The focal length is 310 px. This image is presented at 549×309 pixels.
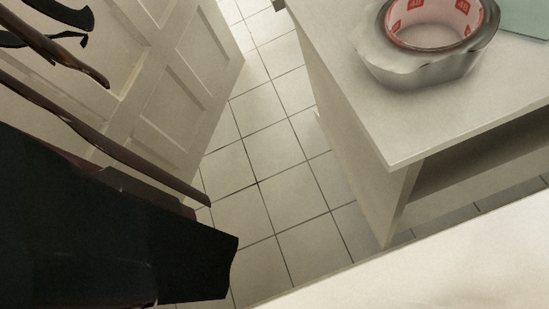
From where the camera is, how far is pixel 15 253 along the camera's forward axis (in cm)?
27.7

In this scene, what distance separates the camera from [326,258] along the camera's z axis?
38.78 inches

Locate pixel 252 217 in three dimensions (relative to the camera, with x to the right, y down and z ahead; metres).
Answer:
(-0.078, 0.225, 1.101)

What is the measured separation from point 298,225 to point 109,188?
2.509 feet

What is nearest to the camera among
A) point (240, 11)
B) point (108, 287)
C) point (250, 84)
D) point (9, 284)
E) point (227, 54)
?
point (9, 284)

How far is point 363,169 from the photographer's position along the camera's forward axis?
0.63 metres

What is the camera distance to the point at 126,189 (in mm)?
426

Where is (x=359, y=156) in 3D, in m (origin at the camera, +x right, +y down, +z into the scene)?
(0.167, 0.004, 0.603)

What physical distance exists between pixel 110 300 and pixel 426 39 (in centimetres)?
46.4

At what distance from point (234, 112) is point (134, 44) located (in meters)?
0.52

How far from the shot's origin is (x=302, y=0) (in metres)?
0.39

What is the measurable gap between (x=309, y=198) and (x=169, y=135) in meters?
0.53

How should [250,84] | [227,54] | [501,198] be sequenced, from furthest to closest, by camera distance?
[250,84] → [227,54] → [501,198]

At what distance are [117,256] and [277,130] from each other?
0.88 metres

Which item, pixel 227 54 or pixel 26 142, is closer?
pixel 26 142

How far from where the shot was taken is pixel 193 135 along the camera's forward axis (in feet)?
3.81

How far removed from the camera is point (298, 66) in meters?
1.30

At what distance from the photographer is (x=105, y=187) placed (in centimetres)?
35.9

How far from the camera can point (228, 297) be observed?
3.339 feet

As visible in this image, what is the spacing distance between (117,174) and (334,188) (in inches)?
30.57

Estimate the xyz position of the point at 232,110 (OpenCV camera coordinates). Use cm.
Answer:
(-17.9, -18.7, 130.5)

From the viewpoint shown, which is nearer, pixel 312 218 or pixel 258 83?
pixel 312 218

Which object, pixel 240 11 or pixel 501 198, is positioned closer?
pixel 501 198
